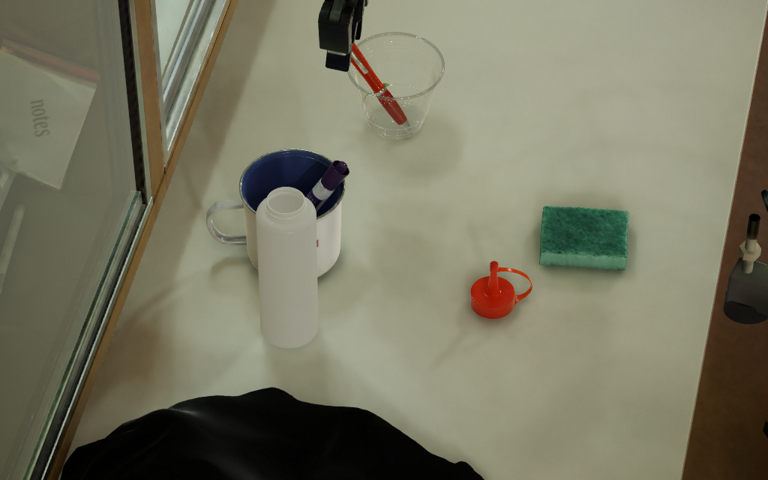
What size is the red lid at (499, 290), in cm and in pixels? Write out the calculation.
Actual size: about 5.5 cm
Edges: (479, 315), (516, 270)
Size in pixels = sqrt((516 - 479)^2 + (315 - 270)^2) = 58 px
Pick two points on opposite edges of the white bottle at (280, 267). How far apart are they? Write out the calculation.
Actual size: about 5.2 cm
Edges: (258, 268), (317, 266)
Size in pixels = sqrt((317 - 258)^2 + (268 - 266)^2) = 59 px
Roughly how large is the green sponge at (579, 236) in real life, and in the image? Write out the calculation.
Actual size: about 8.0 cm
Edges: (540, 234), (626, 240)
Size in pixels = sqrt((626 - 540)^2 + (240 - 234)^2) = 86 px
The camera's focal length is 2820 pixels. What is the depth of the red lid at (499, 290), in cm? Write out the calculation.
Depth = focal length * actual size / size in pixels = 2820 * 5.5 / 58 = 267.4 cm
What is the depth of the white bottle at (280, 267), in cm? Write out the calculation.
Depth = focal length * actual size / size in pixels = 2820 * 5.2 / 59 = 248.5 cm
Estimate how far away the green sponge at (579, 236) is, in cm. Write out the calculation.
Depth = focal length * actual size / size in pixels = 2820 * 8.0 / 86 = 262.3 cm
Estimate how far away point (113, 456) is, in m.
2.333
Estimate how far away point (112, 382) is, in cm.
253.7
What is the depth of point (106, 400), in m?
2.521
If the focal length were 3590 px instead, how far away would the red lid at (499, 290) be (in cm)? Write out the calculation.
Depth = focal length * actual size / size in pixels = 3590 * 5.5 / 58 = 340.4 cm
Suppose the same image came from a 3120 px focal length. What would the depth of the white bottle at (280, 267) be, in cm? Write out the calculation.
Depth = focal length * actual size / size in pixels = 3120 * 5.2 / 59 = 275.0 cm
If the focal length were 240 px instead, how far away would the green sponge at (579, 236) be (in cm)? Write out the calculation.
Depth = focal length * actual size / size in pixels = 240 * 8.0 / 86 = 22.3 cm
